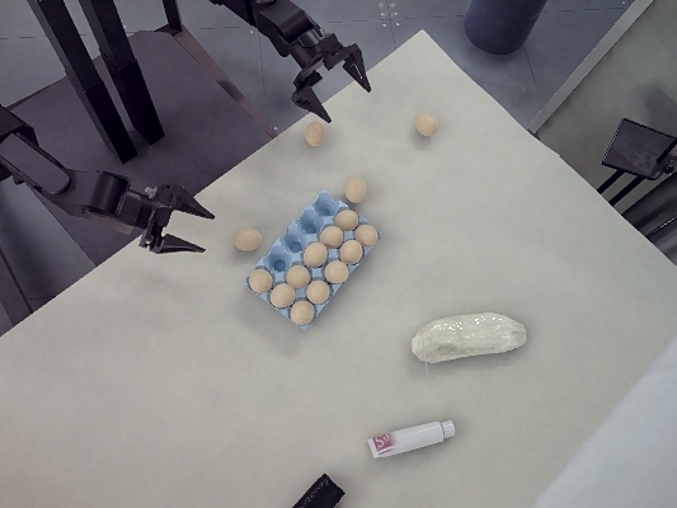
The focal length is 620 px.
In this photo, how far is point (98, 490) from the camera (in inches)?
39.94

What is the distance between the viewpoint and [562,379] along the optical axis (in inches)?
44.45

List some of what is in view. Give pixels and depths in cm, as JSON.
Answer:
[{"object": "white container", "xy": [413, 433], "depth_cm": 104.7}]

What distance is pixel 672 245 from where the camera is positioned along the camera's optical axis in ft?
5.34

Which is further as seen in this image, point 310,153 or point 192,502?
point 310,153

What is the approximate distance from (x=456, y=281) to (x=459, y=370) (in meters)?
0.17

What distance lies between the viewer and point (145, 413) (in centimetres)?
105.9

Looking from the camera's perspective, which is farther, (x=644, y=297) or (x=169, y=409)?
(x=644, y=297)

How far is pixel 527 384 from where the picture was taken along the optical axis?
1.12m

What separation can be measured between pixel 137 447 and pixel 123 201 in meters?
0.40

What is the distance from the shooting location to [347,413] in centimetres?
108.2

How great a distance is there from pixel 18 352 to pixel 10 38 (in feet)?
5.06

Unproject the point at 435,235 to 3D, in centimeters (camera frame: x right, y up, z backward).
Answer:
(18.8, 3.6, -120.7)

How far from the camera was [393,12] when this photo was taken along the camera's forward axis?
7.701ft

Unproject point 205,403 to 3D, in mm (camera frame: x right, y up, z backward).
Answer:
(-226, -254, -1071)

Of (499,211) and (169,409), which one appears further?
(499,211)

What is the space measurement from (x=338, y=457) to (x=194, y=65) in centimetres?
132.4

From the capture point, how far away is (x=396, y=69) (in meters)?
1.33
